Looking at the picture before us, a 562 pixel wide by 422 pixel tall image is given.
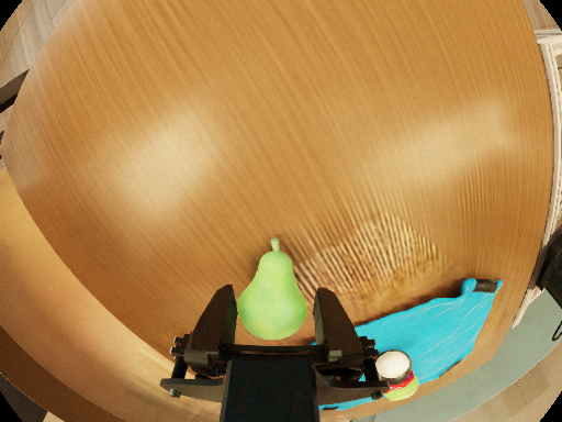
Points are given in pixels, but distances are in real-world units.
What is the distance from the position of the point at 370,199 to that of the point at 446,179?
5.4 centimetres

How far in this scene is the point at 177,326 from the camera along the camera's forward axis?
0.590 ft

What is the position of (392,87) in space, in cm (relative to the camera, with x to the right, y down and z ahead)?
(5.6, -6.3, 9.5)

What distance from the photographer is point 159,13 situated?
0.249ft

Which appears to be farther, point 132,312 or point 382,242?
point 132,312

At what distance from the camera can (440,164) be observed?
0.113 m

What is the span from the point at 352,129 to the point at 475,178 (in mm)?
98

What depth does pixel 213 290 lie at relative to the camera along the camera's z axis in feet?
0.509

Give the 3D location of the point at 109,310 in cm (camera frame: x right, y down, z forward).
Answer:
(-18.0, 10.4, 17.8)

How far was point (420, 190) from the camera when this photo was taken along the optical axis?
0.120 metres

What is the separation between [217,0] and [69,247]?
220 millimetres

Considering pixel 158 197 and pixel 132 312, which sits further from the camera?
pixel 132 312

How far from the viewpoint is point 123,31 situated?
77mm

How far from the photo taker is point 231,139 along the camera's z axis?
109 millimetres

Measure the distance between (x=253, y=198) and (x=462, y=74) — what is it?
14.6cm

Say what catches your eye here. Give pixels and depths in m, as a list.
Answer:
- green pear [271,308]: 0.113 m
- blue cloth [456,322]: 0.185 m

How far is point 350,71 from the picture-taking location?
9.3 centimetres

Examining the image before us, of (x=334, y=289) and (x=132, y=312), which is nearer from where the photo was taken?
(x=334, y=289)
